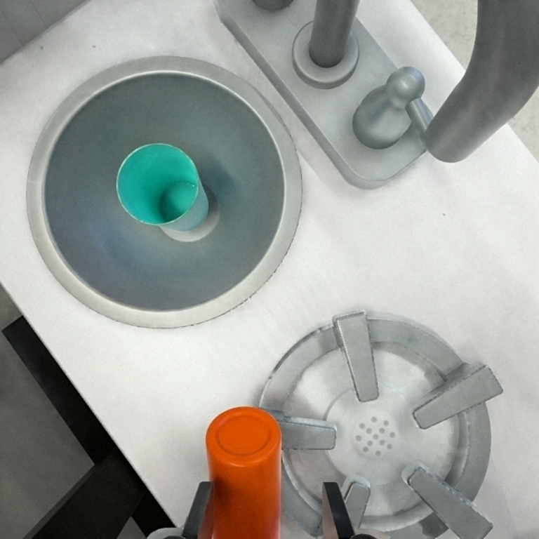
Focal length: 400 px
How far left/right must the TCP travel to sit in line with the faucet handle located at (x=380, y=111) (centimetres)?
right 5.4
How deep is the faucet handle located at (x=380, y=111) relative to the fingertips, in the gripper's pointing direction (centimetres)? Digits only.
2.5
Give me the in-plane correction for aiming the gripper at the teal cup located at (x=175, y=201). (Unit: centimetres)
left 7.0 and up 15.0
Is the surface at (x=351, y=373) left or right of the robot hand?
right
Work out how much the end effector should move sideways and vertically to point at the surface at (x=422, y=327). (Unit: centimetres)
right 9.0 and up 6.5
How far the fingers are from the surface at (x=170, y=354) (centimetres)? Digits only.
10.1
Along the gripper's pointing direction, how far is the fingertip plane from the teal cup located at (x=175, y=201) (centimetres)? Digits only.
12.9
